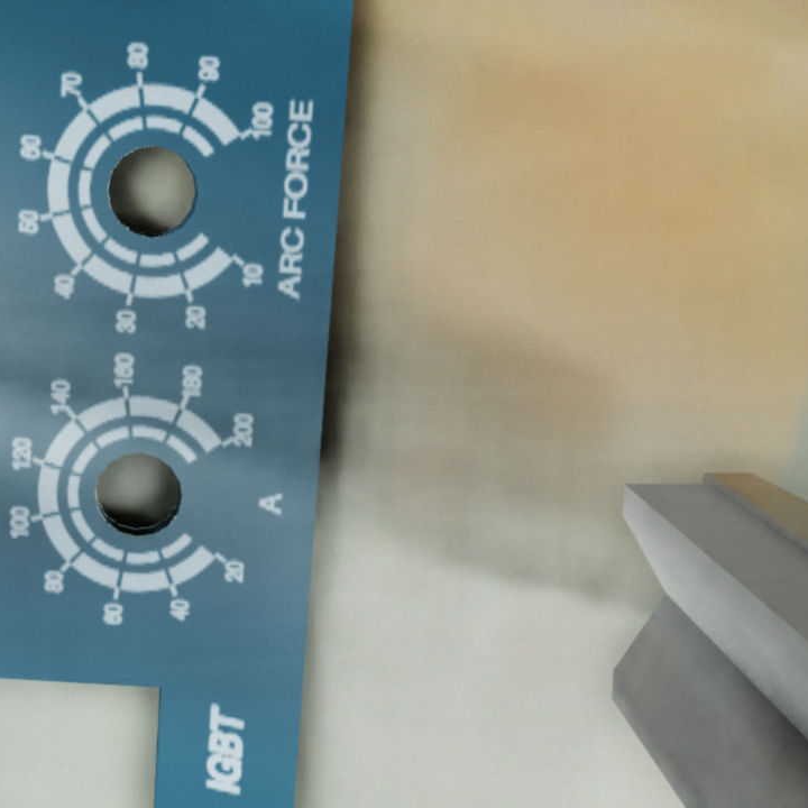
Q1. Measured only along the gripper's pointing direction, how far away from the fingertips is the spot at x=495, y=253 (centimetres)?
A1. 0.6 centimetres

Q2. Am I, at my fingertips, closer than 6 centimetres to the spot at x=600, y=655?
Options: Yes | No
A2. Yes

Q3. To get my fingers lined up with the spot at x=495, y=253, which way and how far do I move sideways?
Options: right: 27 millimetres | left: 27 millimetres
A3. right: 27 millimetres

